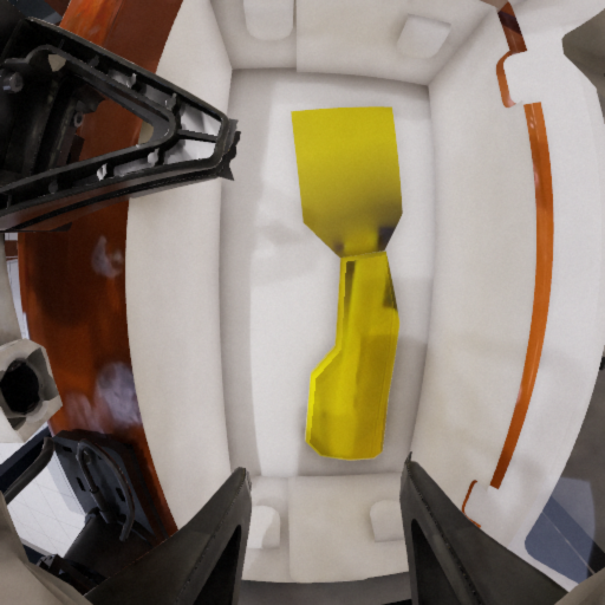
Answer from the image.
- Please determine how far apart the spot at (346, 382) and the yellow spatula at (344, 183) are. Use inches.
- 4.1 inches.
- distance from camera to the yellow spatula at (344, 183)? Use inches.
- 5.8 inches.
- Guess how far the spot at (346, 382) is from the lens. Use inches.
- 6.2 inches.
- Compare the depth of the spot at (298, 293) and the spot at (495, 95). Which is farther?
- The spot at (298, 293).
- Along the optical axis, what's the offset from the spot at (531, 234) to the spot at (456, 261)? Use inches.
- 2.1 inches.
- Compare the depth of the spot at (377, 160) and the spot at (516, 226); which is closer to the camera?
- The spot at (516, 226).
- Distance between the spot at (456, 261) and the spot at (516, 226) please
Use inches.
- 1.9 inches.
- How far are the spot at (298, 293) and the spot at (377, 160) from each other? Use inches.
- 3.3 inches.
